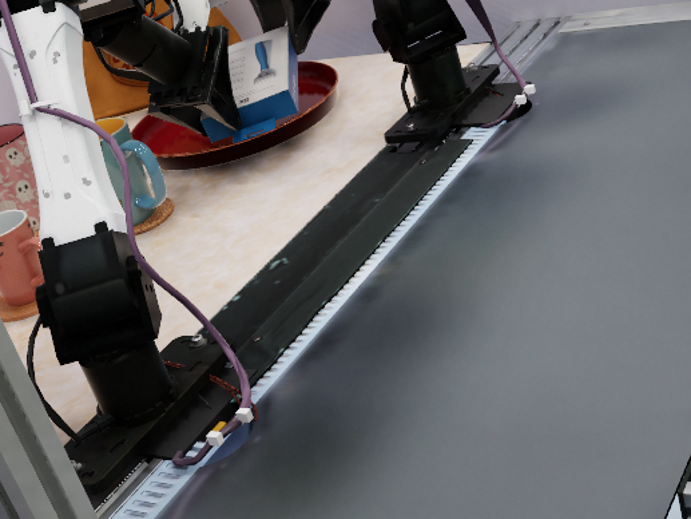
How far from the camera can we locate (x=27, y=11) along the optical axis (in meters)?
0.928

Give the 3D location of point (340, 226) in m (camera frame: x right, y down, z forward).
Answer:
(-0.006, -0.034, 1.212)

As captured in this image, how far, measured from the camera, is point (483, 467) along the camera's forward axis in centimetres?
80.1

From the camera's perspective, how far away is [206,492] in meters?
0.862

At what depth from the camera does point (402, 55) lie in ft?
4.408

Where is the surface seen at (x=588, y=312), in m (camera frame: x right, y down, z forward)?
(0.197, 0.043, 0.938)

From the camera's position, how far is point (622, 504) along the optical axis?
0.732 meters

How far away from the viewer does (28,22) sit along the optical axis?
3.041 ft

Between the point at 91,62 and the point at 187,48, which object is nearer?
the point at 187,48

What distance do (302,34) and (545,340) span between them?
0.712 meters

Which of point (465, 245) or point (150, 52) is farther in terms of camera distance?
point (150, 52)

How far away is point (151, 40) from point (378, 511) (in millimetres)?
674

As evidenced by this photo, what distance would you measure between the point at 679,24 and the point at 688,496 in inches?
36.67

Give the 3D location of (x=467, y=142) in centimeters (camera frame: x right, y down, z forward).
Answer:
(13.8, -13.3, 131.4)

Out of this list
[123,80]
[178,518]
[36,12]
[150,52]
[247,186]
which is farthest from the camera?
[123,80]

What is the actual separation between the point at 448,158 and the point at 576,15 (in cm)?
44.4

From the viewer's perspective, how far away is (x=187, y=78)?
1.309m

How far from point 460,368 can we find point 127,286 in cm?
27.1

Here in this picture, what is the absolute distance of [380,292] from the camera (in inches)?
41.85

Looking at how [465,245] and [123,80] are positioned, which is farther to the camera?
[123,80]

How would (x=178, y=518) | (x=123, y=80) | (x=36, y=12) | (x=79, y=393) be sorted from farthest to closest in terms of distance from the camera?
(x=123, y=80) → (x=79, y=393) → (x=36, y=12) → (x=178, y=518)

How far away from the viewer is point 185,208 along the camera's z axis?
4.512ft
